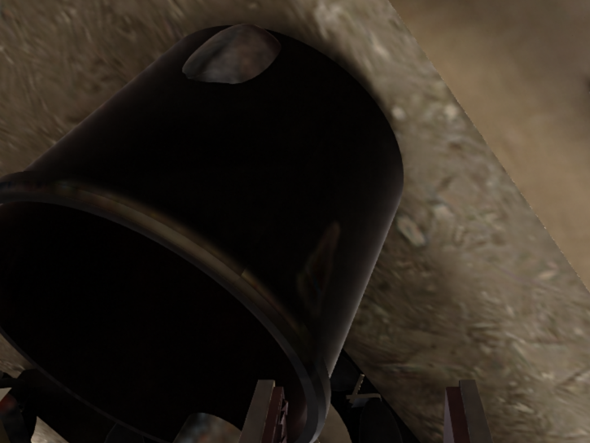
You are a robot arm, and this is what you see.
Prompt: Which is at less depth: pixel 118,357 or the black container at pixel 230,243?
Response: The black container at pixel 230,243

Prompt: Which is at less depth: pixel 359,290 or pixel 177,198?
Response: Pixel 177,198

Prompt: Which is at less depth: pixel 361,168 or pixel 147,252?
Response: Pixel 361,168

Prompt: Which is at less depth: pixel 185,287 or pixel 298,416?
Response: Pixel 298,416

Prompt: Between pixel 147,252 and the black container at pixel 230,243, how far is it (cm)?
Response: 13.1 centimeters

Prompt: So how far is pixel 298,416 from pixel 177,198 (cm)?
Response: 9.2 centimeters

